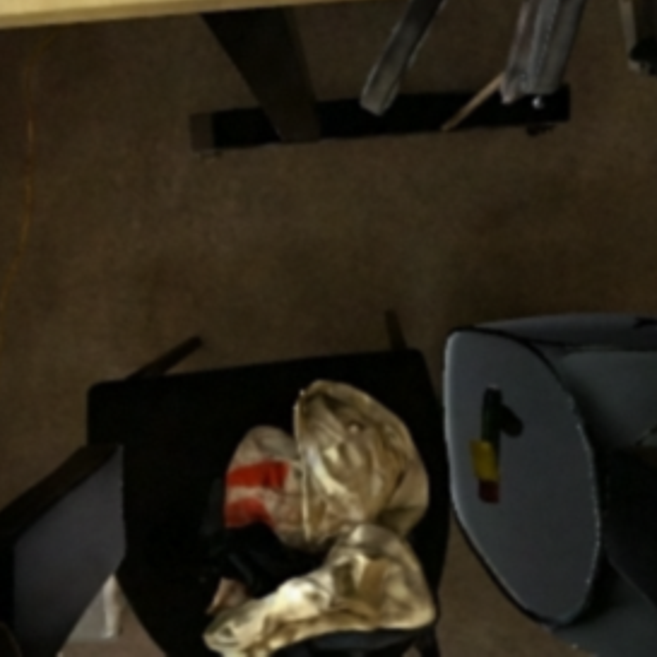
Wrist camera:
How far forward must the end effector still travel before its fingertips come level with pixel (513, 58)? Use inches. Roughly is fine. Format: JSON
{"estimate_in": 12}
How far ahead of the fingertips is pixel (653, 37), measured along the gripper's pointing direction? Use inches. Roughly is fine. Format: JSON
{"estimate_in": 10}
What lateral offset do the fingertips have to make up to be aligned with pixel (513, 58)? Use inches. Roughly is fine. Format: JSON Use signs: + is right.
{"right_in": 6}
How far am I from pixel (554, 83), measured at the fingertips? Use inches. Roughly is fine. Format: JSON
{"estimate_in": 13}
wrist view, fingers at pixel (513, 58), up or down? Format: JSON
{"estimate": "up"}
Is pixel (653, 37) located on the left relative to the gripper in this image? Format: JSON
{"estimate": false}
